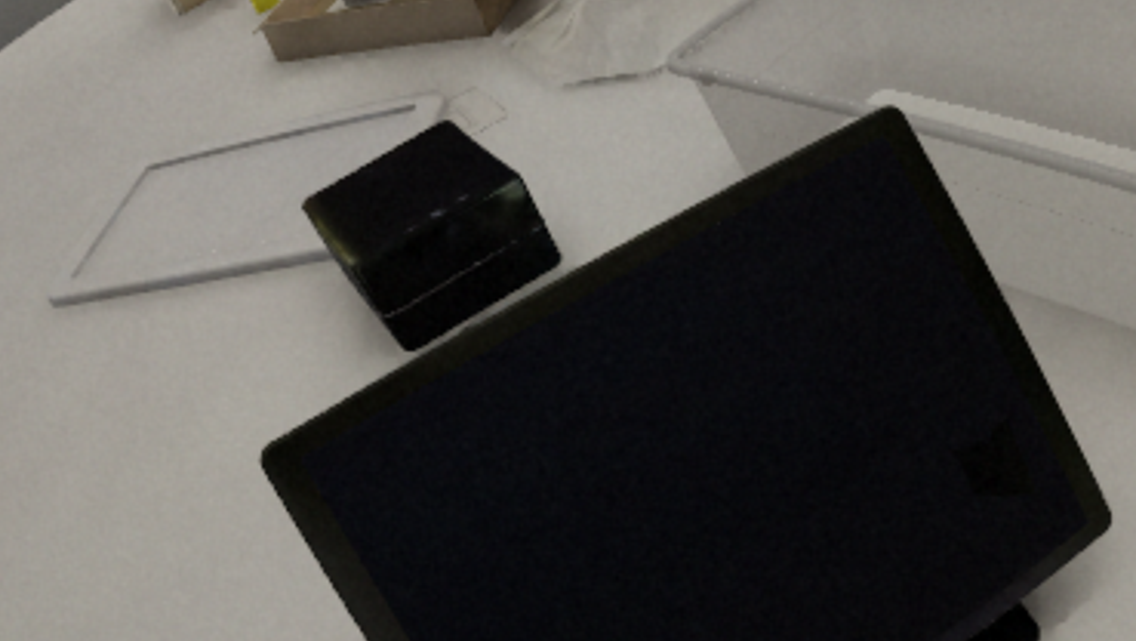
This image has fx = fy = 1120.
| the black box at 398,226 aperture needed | 11.6 centimetres. |
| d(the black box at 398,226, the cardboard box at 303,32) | 48.6 centimetres. |
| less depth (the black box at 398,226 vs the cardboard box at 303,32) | The black box. |
